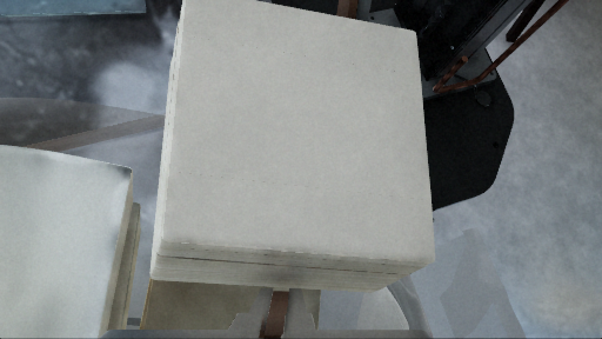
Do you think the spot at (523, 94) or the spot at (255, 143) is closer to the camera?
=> spot at (255, 143)
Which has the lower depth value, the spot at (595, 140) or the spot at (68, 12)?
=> spot at (68, 12)
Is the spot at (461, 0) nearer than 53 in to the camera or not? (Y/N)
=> Y
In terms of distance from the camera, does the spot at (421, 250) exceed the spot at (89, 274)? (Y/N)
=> N
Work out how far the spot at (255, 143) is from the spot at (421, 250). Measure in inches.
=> 2.2
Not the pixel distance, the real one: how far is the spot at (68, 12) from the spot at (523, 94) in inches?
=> 51.4
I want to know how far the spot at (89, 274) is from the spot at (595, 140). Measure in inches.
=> 59.1
